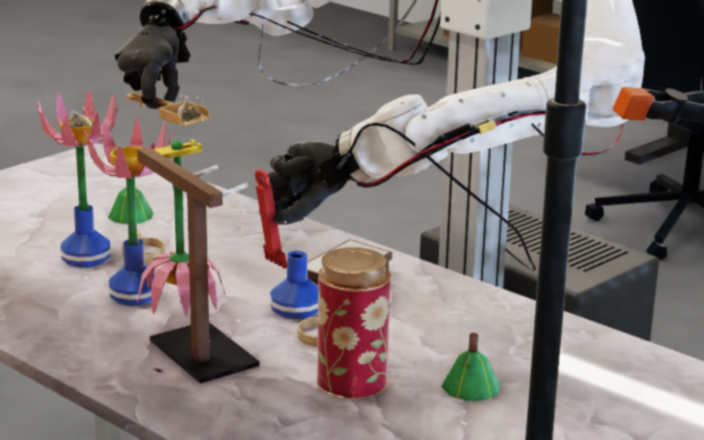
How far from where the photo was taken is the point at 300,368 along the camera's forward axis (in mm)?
2015

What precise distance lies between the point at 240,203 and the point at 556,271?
4.825 feet

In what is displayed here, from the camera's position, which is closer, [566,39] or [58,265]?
[566,39]

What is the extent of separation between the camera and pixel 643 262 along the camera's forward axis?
8.611 ft

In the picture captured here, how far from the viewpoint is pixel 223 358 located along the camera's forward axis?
6.633 feet

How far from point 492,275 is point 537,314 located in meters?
1.317

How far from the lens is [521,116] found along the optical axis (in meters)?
1.856

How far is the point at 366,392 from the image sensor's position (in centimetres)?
193.6

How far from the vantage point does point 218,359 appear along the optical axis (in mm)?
2019

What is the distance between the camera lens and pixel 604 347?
209.6 cm

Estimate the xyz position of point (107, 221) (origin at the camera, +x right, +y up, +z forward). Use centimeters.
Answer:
(-45.2, -0.3, 252.9)

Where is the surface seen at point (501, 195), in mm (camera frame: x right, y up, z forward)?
(273, 44, 2493)

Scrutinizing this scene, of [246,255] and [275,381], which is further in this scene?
[246,255]

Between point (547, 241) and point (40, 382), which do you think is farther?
point (40, 382)

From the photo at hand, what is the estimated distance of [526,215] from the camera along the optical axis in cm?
283.6

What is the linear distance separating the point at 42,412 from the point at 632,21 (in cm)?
190.9

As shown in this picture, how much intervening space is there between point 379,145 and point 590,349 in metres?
0.469
